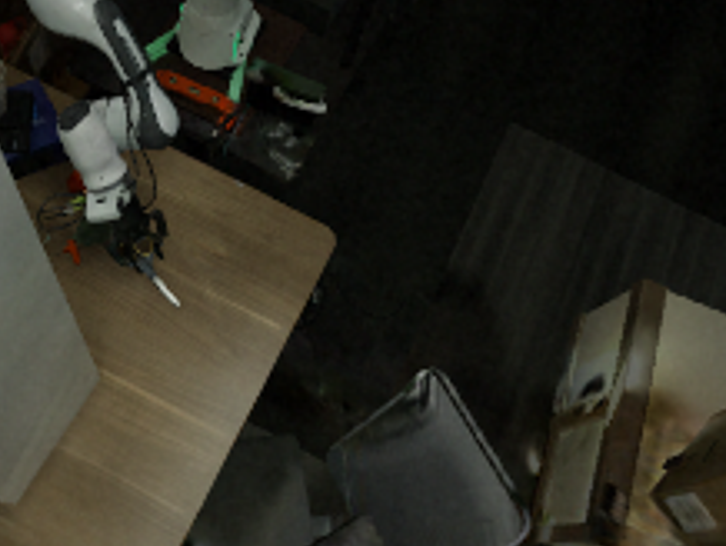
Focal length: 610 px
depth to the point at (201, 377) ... 4.1 ft.
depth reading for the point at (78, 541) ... 3.4 ft.
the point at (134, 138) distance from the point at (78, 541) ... 2.5 ft.
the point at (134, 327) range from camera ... 4.1 ft.
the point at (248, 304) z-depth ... 4.4 ft.
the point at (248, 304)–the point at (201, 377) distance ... 0.6 ft.
